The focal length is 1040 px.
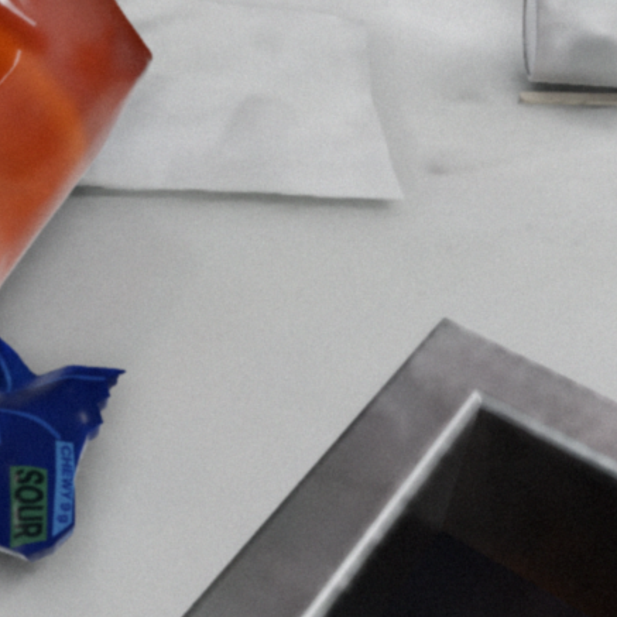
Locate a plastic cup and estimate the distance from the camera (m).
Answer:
(579, 30), 0.306 m

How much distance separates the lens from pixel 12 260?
0.668 feet

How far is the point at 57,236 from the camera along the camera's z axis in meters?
0.249

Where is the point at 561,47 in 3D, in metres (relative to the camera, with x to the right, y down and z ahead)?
(0.076, -0.078, 0.309)

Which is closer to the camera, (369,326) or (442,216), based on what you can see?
(369,326)

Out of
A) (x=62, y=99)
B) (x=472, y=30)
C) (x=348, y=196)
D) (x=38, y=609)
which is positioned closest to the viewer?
(x=38, y=609)

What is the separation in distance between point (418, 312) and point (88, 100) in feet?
0.291

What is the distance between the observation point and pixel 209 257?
0.817 feet

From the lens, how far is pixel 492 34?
1.166 feet

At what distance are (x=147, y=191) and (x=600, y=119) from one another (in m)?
0.145

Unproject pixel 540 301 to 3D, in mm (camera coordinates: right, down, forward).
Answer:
(56, -2, 250)

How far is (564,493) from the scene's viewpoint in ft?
0.730

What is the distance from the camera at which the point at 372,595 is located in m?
0.212

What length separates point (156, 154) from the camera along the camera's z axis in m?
0.272

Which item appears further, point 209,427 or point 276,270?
point 276,270

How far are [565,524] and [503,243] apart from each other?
0.244 feet

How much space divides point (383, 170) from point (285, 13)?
0.093 m

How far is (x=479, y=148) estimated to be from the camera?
29.9 cm
